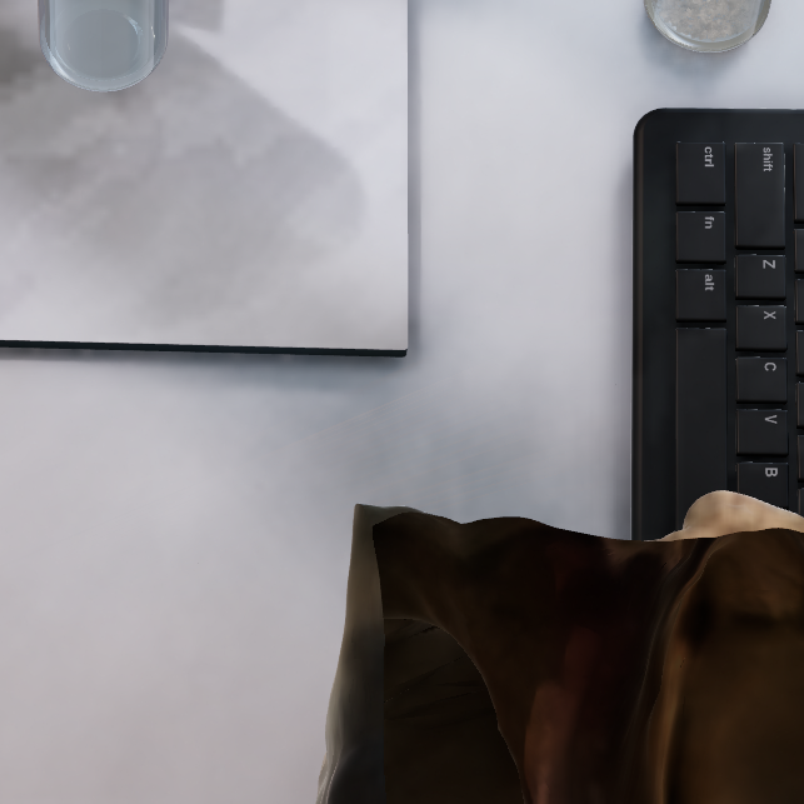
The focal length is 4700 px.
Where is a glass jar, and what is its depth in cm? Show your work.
Location: (126, 45)
Edge pixels: (37, 13), (168, 12)
Span in pixels = √((168 - 37)² + (13 - 12)²) = 131 px
True span ≈ 4.2 cm
Depth = focal length · true span / span in pixels = 4700 · 4.2 / 131 = 150.7 cm
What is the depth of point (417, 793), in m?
1.397
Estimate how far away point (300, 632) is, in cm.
145.2
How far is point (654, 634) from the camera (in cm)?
135.6
